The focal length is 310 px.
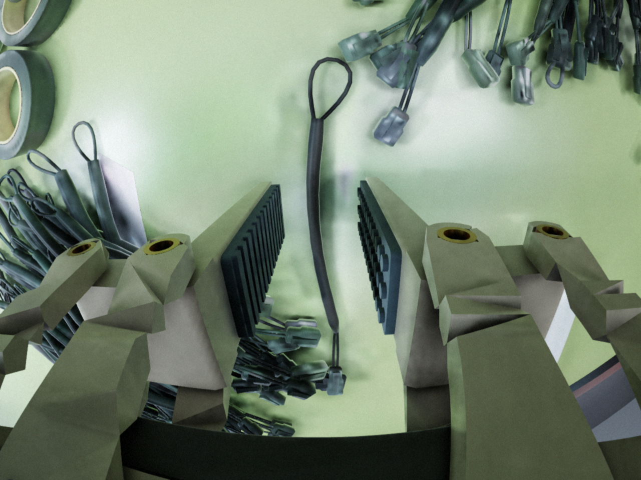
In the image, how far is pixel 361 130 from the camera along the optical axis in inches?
4.53

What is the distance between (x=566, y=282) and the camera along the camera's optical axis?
3.0 centimetres

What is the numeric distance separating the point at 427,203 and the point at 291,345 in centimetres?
9.1

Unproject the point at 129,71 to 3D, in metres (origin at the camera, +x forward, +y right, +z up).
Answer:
(0.104, -0.084, 0.074)

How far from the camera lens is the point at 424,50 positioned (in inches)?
3.61

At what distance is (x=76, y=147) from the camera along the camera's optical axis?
109 mm

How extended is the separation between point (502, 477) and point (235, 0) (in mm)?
143

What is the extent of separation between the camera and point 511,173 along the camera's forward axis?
119mm

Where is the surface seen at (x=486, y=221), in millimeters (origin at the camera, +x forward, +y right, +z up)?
(129, 77, 9)

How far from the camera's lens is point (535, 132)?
0.111 meters

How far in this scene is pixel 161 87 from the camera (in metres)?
0.107

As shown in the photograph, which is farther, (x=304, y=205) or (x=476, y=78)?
(x=304, y=205)

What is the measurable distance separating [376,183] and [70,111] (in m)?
0.150

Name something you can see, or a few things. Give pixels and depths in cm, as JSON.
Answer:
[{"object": "cord", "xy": [312, 151], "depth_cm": 11.3}]

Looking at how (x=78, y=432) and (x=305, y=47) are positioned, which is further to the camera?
(x=305, y=47)

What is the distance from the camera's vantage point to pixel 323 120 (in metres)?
0.111

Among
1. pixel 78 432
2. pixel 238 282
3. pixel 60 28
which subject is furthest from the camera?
pixel 60 28

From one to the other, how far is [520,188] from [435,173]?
0.045m
